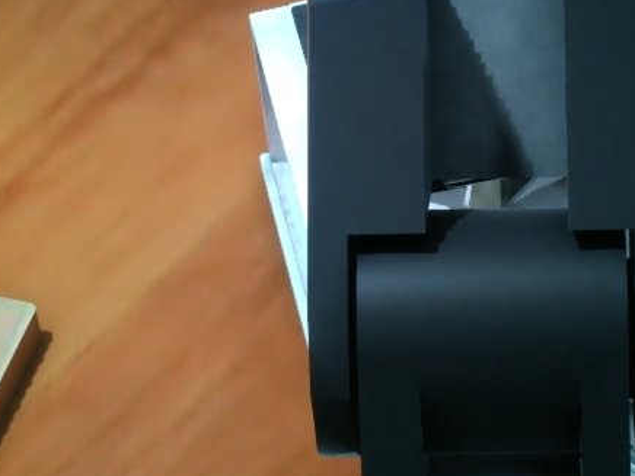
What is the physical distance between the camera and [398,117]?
2.294ft

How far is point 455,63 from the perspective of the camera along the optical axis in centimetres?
73.4

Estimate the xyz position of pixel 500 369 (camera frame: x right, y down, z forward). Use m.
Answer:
(0.044, 0.032, 0.689)

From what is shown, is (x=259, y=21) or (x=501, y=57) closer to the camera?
(x=501, y=57)

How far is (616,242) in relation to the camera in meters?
0.694

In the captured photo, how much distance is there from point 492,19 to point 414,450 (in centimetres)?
11.6

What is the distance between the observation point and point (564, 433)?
69.9cm

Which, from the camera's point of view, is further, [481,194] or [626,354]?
[481,194]

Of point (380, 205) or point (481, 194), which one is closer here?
point (380, 205)

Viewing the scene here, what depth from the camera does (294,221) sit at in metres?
1.193

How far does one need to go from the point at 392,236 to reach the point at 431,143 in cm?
4.7

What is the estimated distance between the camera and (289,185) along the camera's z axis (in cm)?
120.7

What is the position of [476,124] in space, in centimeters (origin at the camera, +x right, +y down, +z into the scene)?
(4.1, -2.9, 73.8)

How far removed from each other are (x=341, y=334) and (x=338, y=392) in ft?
0.048

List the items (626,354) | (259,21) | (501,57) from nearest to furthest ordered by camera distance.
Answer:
(626,354)
(501,57)
(259,21)

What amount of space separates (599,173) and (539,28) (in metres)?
0.055

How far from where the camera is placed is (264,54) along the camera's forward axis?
114.0 cm

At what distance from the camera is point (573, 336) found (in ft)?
2.251

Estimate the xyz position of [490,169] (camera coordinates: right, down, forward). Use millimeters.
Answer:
(45, -18, 740)

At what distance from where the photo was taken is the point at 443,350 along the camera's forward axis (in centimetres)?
68.9

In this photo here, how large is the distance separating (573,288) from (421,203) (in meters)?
0.043

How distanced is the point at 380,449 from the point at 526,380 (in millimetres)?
40

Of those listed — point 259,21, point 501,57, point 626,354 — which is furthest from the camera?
point 259,21
